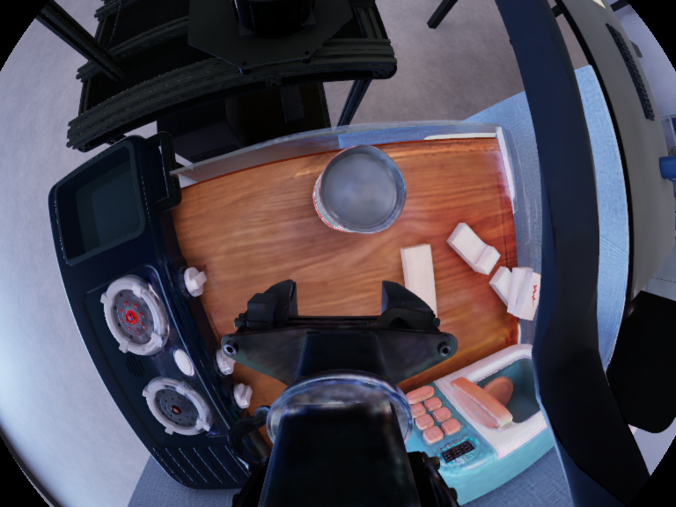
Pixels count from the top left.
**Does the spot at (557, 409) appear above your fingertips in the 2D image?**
no

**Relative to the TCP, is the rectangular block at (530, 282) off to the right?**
yes

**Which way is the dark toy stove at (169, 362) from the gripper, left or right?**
left

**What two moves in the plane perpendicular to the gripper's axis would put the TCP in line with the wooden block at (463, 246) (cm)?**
right 14.4 centimeters / up 1.9 centimeters

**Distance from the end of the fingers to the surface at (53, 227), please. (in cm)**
34.9 centimeters

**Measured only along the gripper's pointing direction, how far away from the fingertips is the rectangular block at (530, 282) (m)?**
0.101 meters

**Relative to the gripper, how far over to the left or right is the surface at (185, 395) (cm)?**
left 16.3 centimeters

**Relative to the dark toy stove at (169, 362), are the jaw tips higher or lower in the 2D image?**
higher

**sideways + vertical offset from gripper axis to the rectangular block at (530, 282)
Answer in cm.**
right 24.1 centimeters / down 2.3 centimeters

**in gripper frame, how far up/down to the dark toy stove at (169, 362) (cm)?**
down 9.2 centimeters

